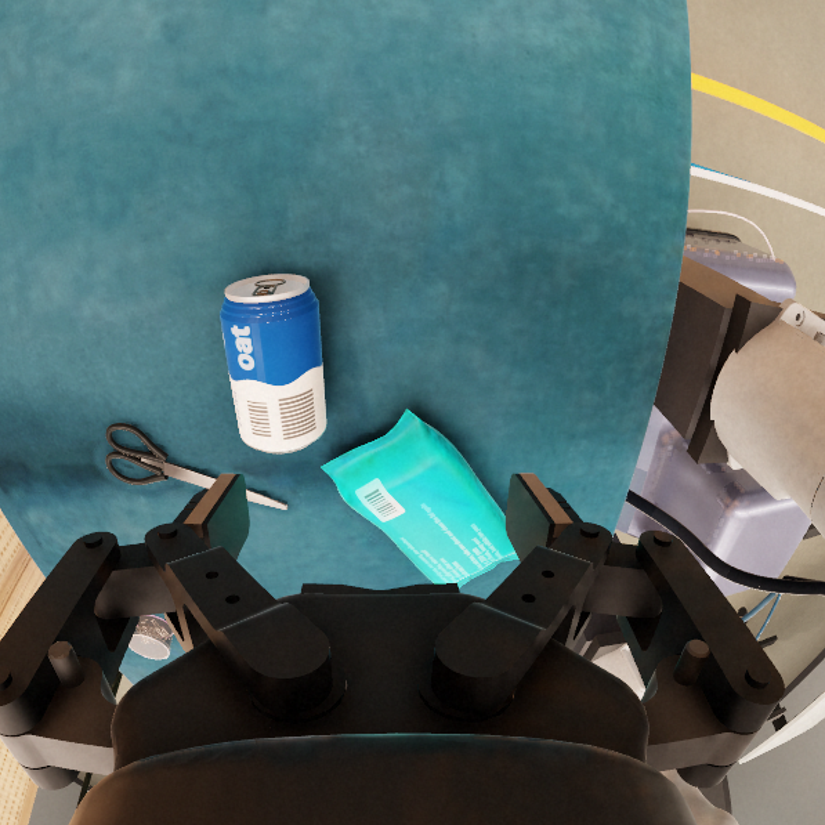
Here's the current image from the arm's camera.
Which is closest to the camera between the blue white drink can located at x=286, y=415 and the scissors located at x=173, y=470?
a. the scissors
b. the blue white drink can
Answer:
b. the blue white drink can
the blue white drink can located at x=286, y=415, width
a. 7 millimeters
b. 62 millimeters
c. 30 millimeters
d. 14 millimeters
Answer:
b. 62 millimeters
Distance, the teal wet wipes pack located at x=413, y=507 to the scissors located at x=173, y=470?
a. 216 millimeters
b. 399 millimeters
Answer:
a. 216 millimeters
